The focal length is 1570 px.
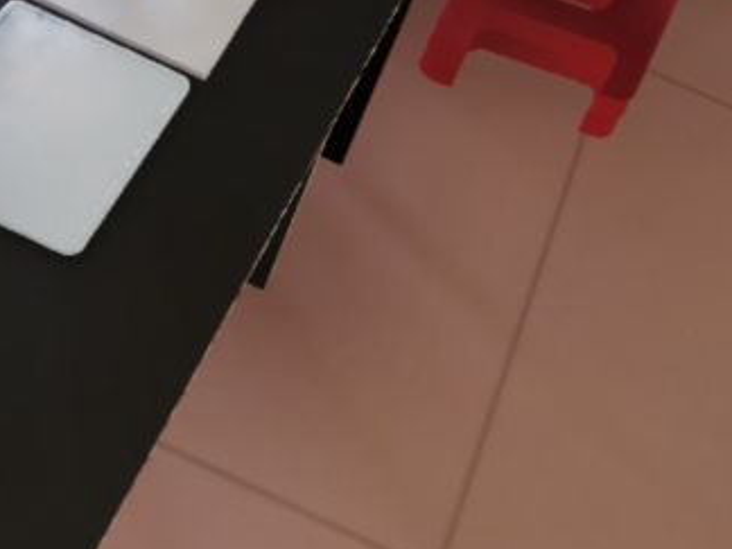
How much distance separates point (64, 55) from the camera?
142.4 centimetres

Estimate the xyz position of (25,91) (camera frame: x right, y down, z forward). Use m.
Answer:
(-0.304, -0.164, 1.380)

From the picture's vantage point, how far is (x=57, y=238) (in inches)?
50.58

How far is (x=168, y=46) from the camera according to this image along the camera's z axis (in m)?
1.47

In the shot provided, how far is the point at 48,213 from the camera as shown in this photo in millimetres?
1299

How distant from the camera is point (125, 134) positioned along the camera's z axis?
1.38 metres

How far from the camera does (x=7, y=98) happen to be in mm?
1368

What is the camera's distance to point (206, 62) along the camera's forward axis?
57.91 inches

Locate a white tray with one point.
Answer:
(66,93)

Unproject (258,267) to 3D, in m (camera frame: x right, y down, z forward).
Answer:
(-0.156, -0.010, 2.253)

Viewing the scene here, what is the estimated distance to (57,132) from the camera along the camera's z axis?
1.36 meters
